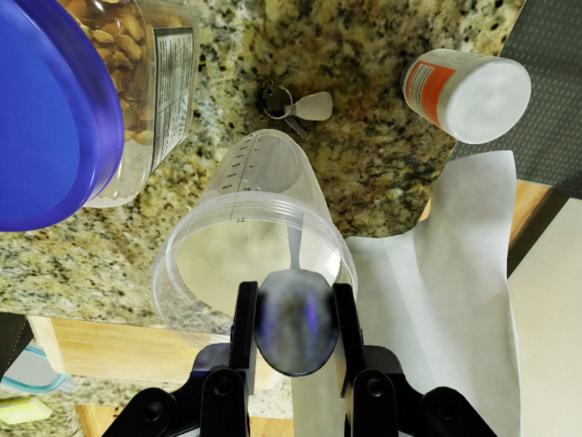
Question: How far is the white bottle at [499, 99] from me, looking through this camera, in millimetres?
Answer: Approximately 188 mm.

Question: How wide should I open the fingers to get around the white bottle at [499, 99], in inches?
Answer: 2.1 in

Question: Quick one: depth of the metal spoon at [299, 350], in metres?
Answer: 0.100 m from the camera.

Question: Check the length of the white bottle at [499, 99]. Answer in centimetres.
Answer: around 8.8 cm

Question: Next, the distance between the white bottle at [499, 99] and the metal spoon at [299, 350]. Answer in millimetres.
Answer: Close to 191 mm.

